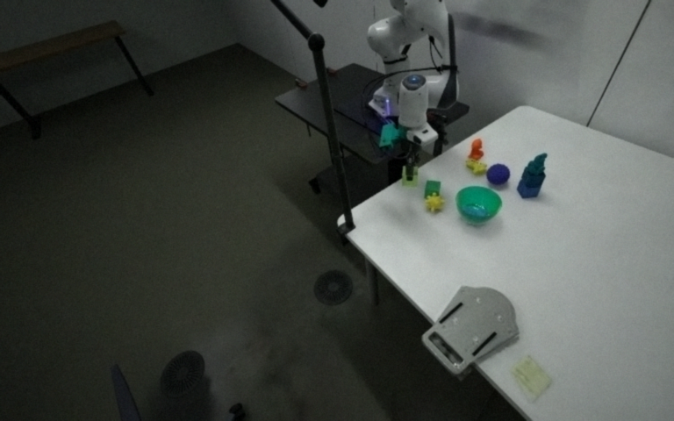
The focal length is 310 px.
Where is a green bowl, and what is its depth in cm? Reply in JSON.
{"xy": [479, 198], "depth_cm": 116.9}
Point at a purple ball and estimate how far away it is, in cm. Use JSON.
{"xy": [500, 176], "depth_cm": 119.4}
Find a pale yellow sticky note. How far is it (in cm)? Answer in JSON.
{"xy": [530, 376], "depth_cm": 78.5}
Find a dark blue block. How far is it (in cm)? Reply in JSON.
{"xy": [529, 176], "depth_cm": 111.5}
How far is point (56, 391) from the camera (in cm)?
155.4
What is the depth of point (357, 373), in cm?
143.0
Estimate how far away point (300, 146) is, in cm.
274.4
